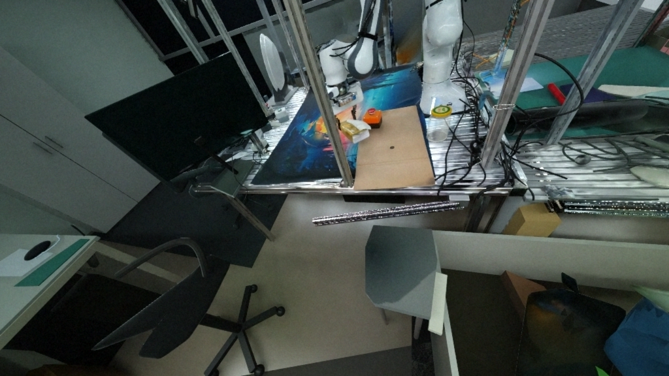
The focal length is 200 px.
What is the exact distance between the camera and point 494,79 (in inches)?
43.21

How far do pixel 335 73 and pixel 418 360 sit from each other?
1.333 metres

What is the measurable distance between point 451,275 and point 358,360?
630 millimetres

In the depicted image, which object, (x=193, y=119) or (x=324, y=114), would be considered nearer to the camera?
(x=324, y=114)

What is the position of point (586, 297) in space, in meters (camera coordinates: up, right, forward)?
(-0.325, 0.749, 0.595)

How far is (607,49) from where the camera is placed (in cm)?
52.3

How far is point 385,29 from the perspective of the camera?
1.516 meters

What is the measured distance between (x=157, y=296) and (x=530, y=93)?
8.303 feet

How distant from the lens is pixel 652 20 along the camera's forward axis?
2.952 feet

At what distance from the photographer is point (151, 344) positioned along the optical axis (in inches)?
30.85

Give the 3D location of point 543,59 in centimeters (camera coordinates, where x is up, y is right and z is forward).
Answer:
(72.1, 117.0, 111.8)

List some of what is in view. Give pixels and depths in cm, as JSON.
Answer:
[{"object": "computer monitor", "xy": [221, 98], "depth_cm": 84.3}, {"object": "brown cardboard sheet", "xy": [407, 151], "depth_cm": 82.8}, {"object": "tissue pack", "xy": [355, 136], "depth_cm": 87.1}, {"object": "clear container", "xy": [438, 134], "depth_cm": 81.2}]

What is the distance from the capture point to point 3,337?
2.548ft

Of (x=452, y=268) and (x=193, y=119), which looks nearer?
(x=193, y=119)

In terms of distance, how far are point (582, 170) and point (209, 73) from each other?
135.3 centimetres

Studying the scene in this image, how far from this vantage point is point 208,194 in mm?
1534

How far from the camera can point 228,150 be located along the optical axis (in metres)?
1.283

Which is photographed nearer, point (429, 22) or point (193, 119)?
point (429, 22)
